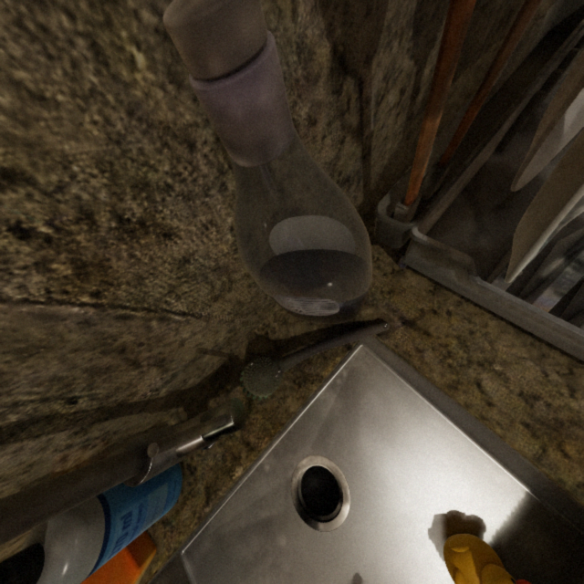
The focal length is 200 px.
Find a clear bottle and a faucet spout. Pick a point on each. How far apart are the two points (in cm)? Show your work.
Clear bottle: pixel (287, 229), depth ≈ 10.2 cm
Faucet spout: pixel (81, 481), depth ≈ 14.3 cm
Offset in the image plane ≈ 22.5 cm
Depth offset = 14.3 - 10.2 = 4.1 cm
Straight-line distance = sqrt(offset in the image plane^2 + depth offset^2) = sqrt(22.5^2 + 4.1^2) = 22.9 cm
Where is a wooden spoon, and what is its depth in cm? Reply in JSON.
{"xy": [442, 80], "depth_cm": 11.7}
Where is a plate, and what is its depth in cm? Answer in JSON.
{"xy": [547, 140], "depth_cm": 21.6}
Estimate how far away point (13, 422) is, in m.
0.137
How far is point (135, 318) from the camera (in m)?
0.153
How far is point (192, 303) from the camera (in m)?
0.185
